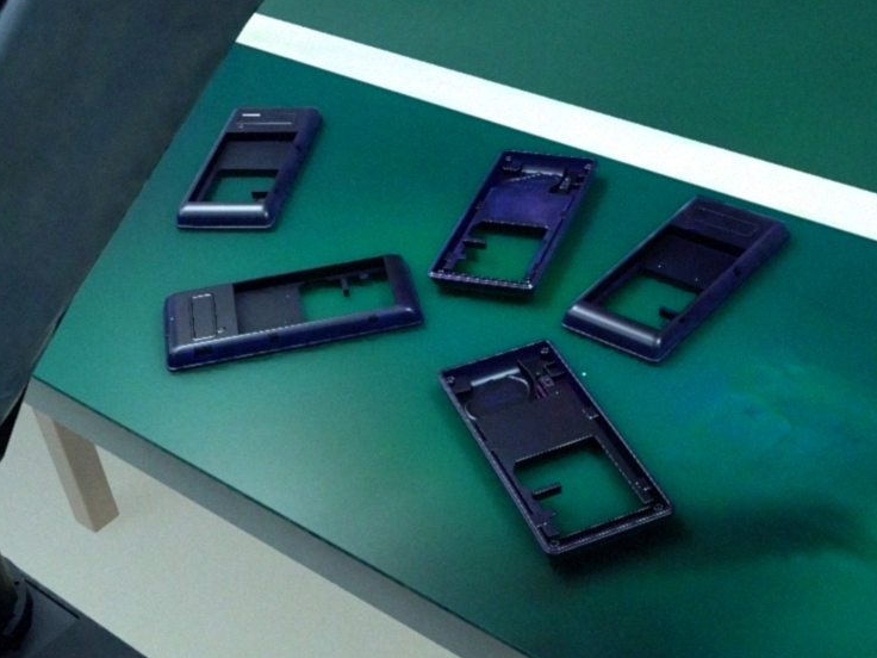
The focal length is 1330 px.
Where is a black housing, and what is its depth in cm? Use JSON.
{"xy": [278, 317], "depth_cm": 65.2}
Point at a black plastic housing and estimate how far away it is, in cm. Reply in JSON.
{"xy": [552, 415], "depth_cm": 57.4}
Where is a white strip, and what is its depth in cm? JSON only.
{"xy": [764, 177], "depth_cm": 72.0}
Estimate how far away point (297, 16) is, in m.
0.942
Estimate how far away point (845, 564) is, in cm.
50.6
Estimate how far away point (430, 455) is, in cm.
57.3
